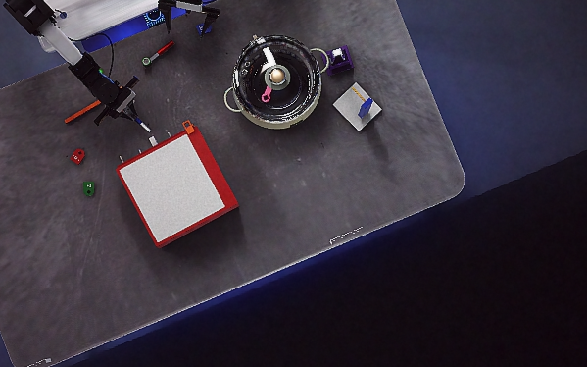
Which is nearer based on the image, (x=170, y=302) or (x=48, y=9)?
(x=48, y=9)

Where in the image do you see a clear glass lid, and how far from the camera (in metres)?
(273, 90), 4.452 metres

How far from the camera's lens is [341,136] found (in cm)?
460.5

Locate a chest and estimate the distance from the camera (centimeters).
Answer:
[184,172], 446.1 centimeters

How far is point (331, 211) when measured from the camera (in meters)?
4.59

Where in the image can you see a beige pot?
[273, 124]

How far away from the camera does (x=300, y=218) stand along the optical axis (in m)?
4.59

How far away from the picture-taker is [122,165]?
4461 mm

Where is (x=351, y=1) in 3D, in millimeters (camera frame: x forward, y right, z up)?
(4636, 163, 513)

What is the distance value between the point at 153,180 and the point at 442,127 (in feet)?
2.71

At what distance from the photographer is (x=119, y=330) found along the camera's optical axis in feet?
14.95

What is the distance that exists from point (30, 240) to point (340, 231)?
86.3 cm

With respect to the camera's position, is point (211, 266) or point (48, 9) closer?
point (48, 9)

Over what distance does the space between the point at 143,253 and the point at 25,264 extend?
1.077ft

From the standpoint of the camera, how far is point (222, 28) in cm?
462.7

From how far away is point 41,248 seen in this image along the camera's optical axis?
4.57 meters

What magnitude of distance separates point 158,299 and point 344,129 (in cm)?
70.5

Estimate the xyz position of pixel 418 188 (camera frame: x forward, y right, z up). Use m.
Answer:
(4.595, 0.351, -0.015)

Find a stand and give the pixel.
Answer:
(361, 110)

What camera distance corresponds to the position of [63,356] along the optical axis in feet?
14.93
